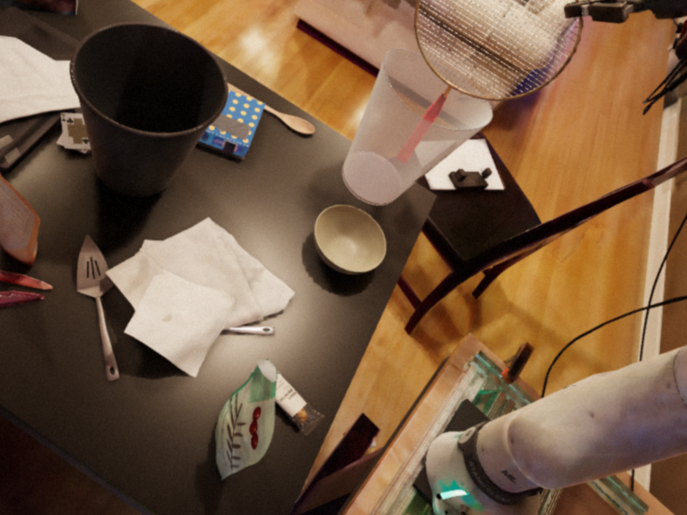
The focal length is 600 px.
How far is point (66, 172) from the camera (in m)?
1.222
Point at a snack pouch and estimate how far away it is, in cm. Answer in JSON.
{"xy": [238, 446], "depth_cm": 92.6}
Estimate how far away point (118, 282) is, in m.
1.081
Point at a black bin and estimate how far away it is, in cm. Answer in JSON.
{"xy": [175, 87], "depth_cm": 123.3}
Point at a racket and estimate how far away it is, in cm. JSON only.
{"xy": [437, 107], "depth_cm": 123.5}
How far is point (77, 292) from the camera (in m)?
1.089
